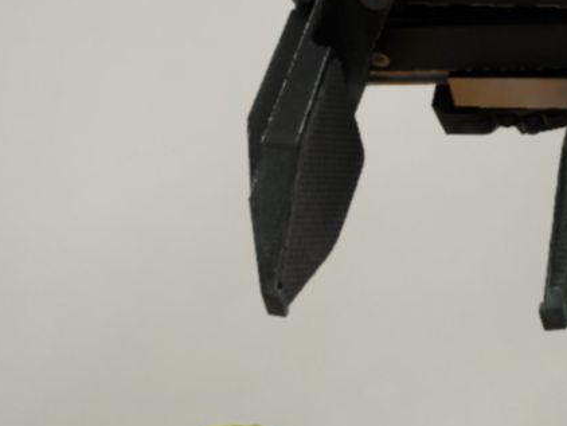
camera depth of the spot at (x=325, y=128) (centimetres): 58
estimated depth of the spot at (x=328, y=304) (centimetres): 86
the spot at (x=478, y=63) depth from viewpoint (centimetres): 62
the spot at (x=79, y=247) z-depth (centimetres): 89
